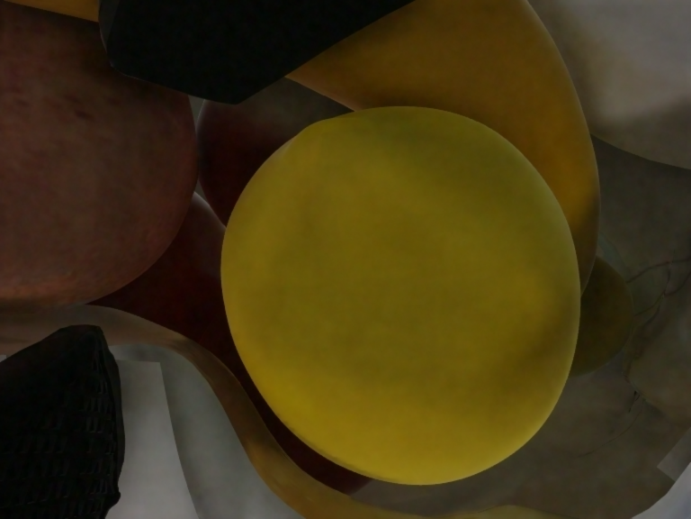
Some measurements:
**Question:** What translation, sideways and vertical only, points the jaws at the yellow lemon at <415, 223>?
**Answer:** 0.1 in left, 0.8 in up

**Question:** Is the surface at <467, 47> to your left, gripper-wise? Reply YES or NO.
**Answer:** NO

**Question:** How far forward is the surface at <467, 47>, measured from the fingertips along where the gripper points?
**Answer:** 1.6 in

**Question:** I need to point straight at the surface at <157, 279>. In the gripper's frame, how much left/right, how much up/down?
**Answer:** 2.4 in left, 0.7 in down

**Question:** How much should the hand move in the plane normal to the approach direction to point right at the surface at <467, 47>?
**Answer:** 0.4 in right, 1.6 in up

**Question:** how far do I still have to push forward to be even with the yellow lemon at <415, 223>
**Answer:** 0.3 in

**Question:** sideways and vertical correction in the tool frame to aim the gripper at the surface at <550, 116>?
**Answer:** 1.2 in right, 1.1 in up

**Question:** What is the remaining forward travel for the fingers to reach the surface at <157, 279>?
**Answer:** 3.1 in

